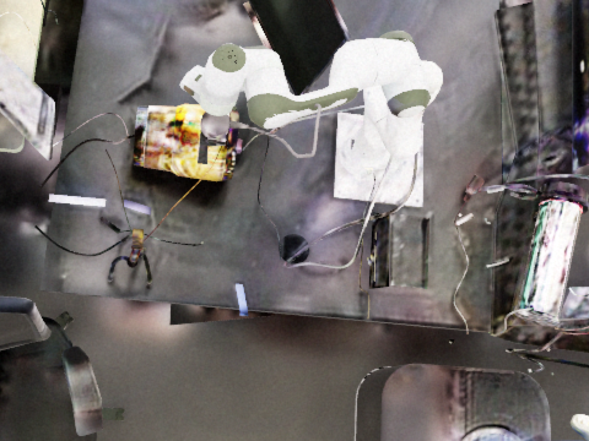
**what depth is the surface at (356, 30) at**
2.54 m

**So how far away from us is the surface at (128, 33) in this picture?**
2.36 m

**Say how far the surface at (490, 232) is from the surface at (70, 223).**
1.39 m

**Say the depth of the surface at (302, 295).**
2.26 m

**Could you work out the distance between the surface at (431, 146) and the surface at (411, 423)?**
0.95 m

